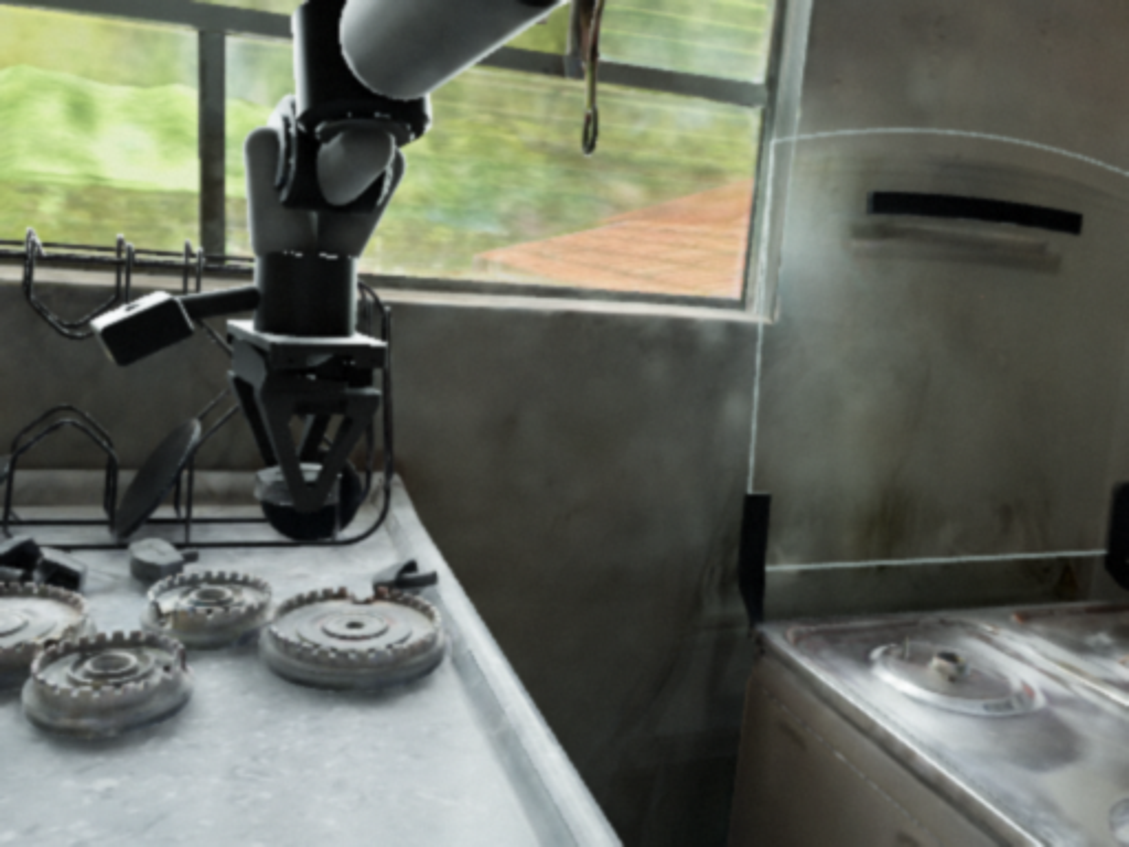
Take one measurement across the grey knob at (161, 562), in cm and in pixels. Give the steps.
True size ≈ 4.0 cm
Edges: (130, 562), (197, 562)
Apparent size = 197 - 130 = 67 px
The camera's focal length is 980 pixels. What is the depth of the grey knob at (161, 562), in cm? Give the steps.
Distance = focal length × true size / apparent size = 980 × 4.0 / 67 = 58.5 cm
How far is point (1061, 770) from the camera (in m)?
0.651
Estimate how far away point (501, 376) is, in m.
0.849
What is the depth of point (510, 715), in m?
0.448
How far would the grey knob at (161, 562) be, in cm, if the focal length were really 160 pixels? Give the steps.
Distance = focal length × true size / apparent size = 160 × 4.0 / 67 = 9.6 cm
